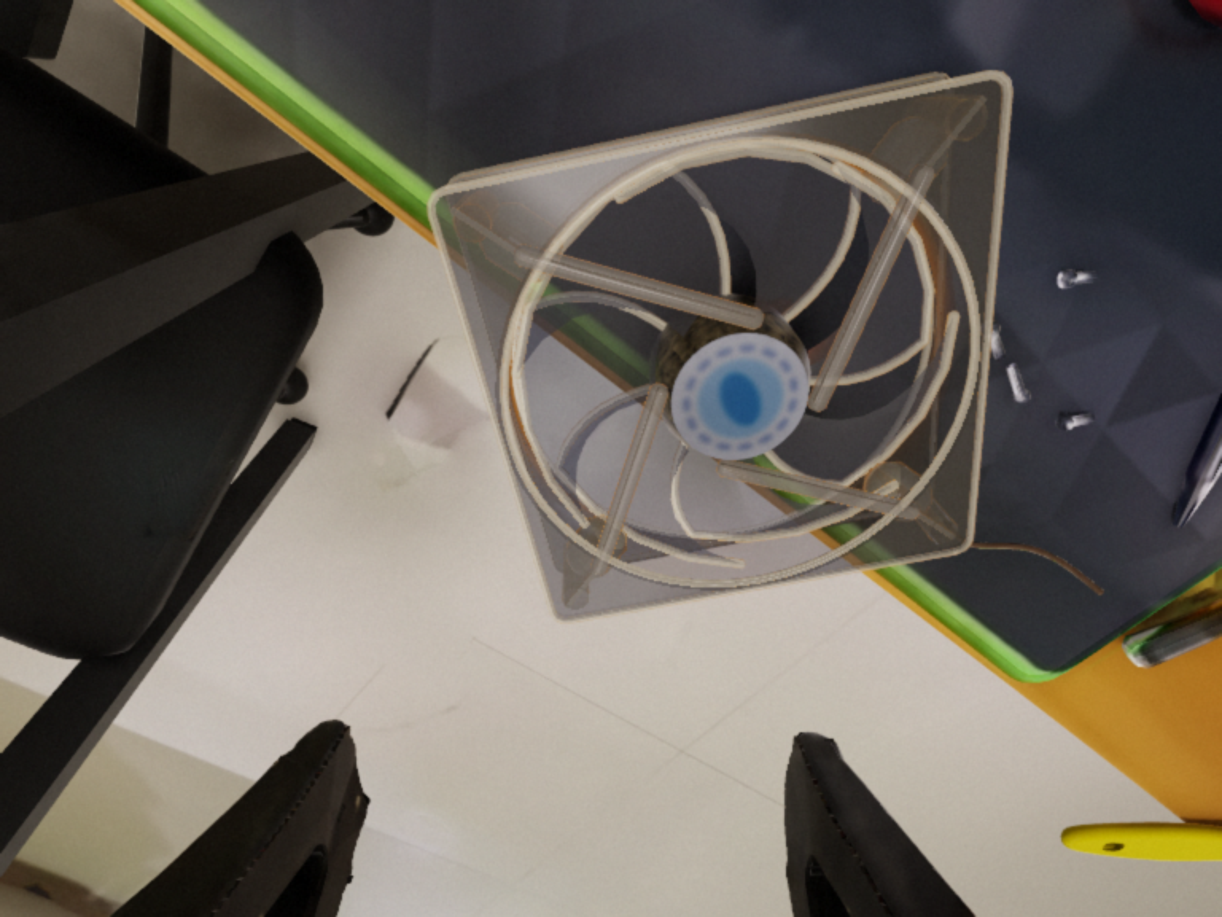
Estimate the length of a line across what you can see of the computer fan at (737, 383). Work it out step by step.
Real size ≈ 12.1 cm
Edge pixels: (493, 428), (991, 338)
Apparent size = √((991 − 493)² + (428 − 338)²) = 506 px
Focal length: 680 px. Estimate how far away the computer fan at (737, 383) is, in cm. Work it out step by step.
Distance from the camera = focal length × real size / apparent size = 680 × 12.1 / 506 = 16.3 cm
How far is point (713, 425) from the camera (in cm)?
17.0
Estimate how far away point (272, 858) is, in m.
0.071
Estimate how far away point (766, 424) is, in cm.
17.0
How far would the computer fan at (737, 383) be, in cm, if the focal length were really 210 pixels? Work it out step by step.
Distance from the camera = focal length × real size / apparent size = 210 × 12.1 / 506 = 5.0 cm
